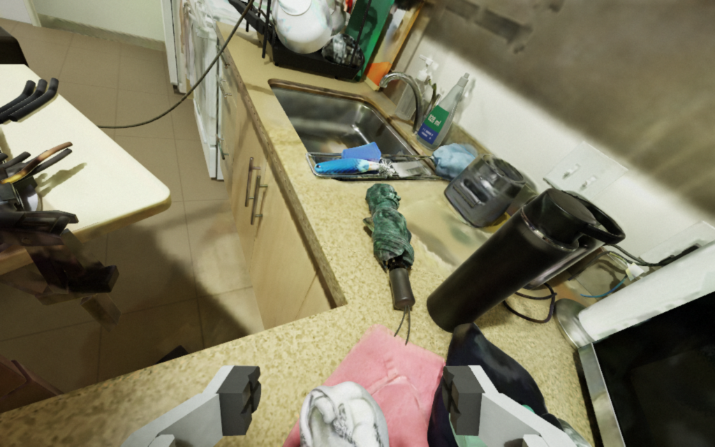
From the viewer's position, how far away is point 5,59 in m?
0.45

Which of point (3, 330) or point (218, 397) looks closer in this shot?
point (218, 397)

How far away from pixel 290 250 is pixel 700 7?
3.185ft

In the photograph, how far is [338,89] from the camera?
1045 millimetres

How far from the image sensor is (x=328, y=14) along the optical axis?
3.055ft

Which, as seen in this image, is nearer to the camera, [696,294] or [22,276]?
[22,276]

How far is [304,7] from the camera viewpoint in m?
0.87

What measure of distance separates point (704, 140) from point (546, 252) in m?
0.54

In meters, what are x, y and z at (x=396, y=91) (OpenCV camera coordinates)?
(0.169, -0.564, 1.151)

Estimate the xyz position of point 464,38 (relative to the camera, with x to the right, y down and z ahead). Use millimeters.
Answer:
(358, -618, 895)

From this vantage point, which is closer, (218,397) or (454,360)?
(218,397)

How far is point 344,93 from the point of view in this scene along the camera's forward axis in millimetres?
1067

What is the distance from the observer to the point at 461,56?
912 millimetres

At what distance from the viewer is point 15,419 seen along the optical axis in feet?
0.73

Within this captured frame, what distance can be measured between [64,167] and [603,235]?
0.66m

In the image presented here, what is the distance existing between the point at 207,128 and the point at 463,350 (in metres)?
1.63

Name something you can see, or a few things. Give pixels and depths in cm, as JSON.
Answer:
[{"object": "black tumbler bottle", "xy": [495, 258], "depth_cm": 34.1}, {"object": "dish brush", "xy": [365, 165], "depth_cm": 64.7}, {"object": "green folded pocket umbrella", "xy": [387, 235], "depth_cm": 47.4}, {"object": "dish soap bottle", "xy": [432, 133], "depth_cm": 91.6}]

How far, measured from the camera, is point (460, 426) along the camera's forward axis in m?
0.10
